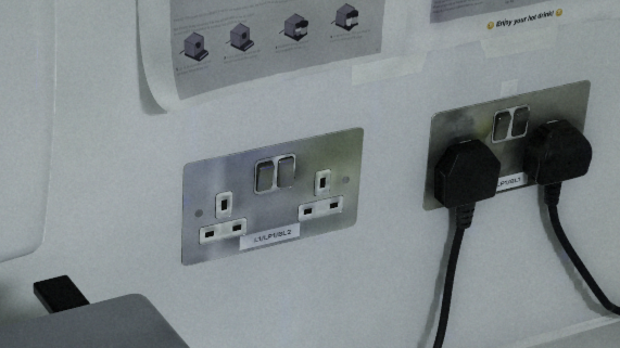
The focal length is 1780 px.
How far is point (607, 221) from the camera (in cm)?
148.4
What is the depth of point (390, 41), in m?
1.276
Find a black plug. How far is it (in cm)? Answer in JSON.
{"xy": [468, 178], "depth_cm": 135.3}
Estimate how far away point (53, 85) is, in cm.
102.7
